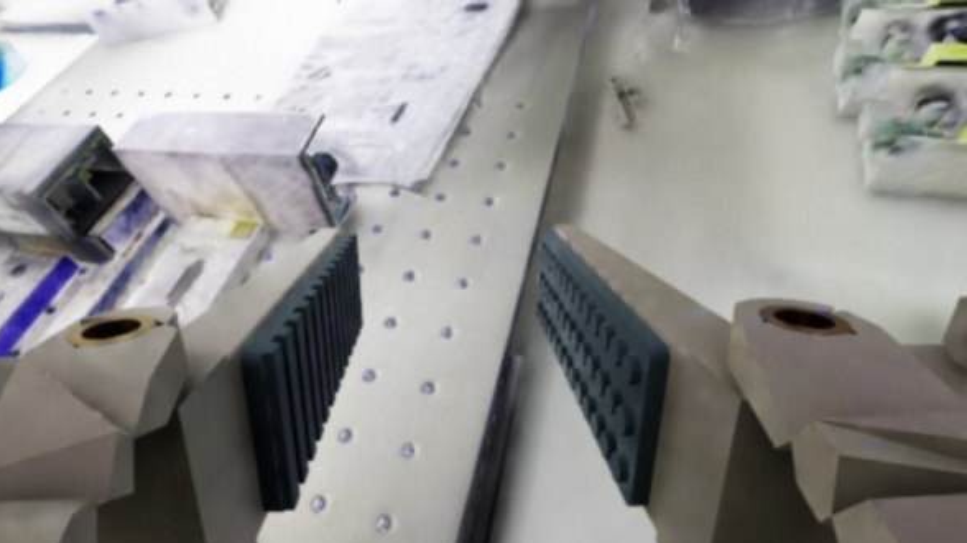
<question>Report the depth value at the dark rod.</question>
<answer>17.7 centimetres</answer>
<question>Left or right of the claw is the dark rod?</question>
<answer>Right</answer>
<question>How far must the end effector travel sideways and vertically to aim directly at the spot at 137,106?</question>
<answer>Left 21.6 centimetres and up 3.6 centimetres</answer>
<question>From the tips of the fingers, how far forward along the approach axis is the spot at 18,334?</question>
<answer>13.2 centimetres</answer>
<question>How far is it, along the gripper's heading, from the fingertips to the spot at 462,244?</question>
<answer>13.6 centimetres</answer>
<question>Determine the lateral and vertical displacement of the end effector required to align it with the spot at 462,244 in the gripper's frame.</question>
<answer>Right 0.9 centimetres and down 2.6 centimetres</answer>
